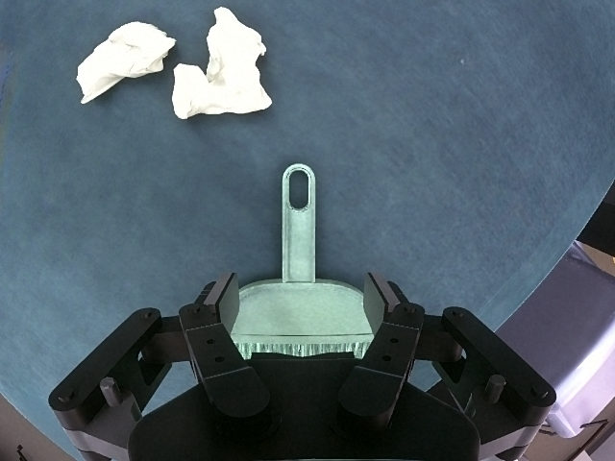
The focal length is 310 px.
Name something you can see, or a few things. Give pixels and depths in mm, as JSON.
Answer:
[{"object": "white paper scrap", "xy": [132, 57], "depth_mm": 150}]

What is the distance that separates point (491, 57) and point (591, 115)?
0.126 metres

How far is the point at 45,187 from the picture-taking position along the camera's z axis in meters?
0.188

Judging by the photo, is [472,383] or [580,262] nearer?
[472,383]

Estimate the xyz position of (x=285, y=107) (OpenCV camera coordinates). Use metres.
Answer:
(-0.014, -0.077, 0.182)

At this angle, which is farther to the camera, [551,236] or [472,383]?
[551,236]

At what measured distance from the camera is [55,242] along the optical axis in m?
0.201

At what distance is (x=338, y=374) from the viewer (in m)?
0.077

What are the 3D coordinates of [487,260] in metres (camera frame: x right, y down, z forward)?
(0.142, 0.024, 0.214)

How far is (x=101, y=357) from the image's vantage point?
7.3 centimetres

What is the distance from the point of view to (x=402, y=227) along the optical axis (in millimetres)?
205

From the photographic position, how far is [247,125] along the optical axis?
0.185m

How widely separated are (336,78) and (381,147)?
5.3 cm

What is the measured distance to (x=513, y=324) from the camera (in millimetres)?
369

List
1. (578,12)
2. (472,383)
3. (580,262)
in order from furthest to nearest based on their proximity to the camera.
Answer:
(580,262)
(578,12)
(472,383)

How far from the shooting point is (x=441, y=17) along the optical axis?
0.166 m

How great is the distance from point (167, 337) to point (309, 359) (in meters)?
0.054

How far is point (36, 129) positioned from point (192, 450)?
0.884 ft
